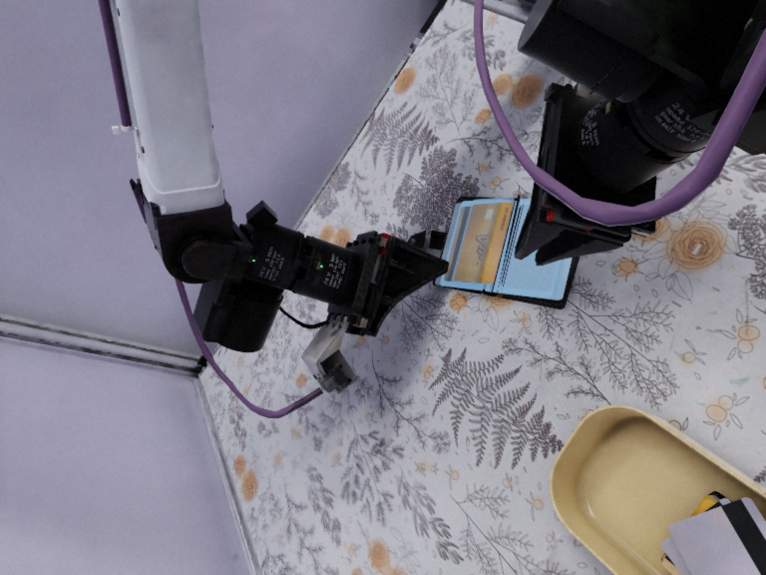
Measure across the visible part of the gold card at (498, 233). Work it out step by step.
Actual size ≈ 8.5 cm
Opposite edges: (486, 283), (506, 202)
Size in pixels = √((506 − 486)² + (283 − 202)²) = 83 px
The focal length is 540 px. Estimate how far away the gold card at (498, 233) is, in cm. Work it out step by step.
Distance from the camera = focal length × actual size ÷ size in pixels = 540 × 8.5 ÷ 83 = 55.3 cm
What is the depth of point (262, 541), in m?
0.687
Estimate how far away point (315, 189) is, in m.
0.905
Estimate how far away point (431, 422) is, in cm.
55.5
